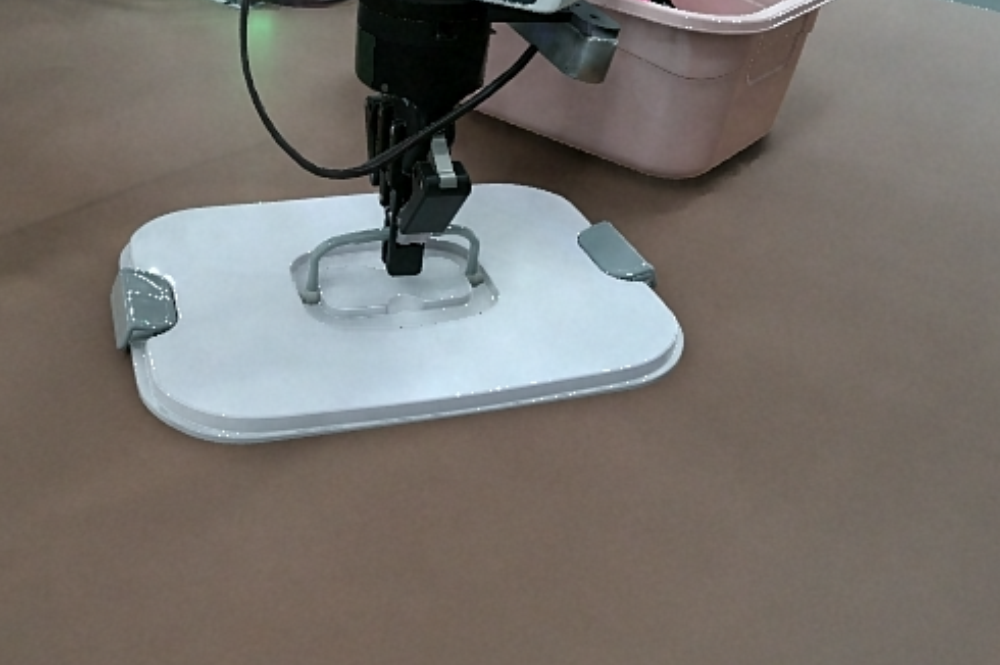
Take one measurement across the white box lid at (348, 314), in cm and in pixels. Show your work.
True span ≈ 33.4 cm
Endpoints: (114, 334), (652, 289)
Span in the image = sqrt((652 - 114)^2 + (334 - 289)^2) = 540 px
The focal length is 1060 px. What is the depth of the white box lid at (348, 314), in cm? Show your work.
Depth = focal length * true span / span in the image = 1060 * 33.4 / 540 = 65.6 cm
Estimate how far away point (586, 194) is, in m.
0.82
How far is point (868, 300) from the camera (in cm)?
71.1
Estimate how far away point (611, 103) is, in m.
0.84
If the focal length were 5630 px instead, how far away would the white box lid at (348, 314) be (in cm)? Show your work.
Depth = focal length * true span / span in the image = 5630 * 33.4 / 540 = 348.2 cm
